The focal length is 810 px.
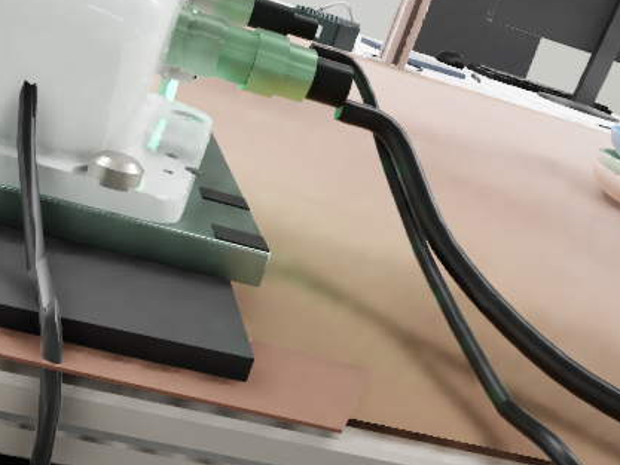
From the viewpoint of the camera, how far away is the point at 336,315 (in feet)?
0.951

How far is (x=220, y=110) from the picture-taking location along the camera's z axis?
566mm

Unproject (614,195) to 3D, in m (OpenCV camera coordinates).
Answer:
(0.260, -0.032, 0.740)

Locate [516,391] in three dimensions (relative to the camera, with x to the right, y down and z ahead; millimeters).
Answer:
(69, 53, 283)

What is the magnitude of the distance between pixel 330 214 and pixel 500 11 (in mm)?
1683

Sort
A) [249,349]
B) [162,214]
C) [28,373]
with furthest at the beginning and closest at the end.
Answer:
[162,214] > [249,349] > [28,373]

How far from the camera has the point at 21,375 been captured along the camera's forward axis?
19.2 cm

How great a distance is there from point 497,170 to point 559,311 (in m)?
0.348

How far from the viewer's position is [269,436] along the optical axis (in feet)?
0.693

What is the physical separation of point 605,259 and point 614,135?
26.3 centimetres

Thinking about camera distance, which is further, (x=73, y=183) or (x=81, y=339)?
(x=73, y=183)

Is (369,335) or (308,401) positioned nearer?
(308,401)

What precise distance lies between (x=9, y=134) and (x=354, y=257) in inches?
6.68

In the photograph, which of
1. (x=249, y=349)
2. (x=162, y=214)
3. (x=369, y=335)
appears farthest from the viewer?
(x=369, y=335)

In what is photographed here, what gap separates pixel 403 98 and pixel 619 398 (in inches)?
30.31

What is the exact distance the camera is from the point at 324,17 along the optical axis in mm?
1421

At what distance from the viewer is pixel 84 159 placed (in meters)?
0.246

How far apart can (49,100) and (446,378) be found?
0.154 m

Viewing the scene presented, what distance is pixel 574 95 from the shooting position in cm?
207.2

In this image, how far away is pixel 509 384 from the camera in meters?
0.287

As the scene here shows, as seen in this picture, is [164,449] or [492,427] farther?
[492,427]

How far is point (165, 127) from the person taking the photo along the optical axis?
33.4 centimetres

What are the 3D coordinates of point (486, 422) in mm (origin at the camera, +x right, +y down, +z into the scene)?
(53, 57, 253)
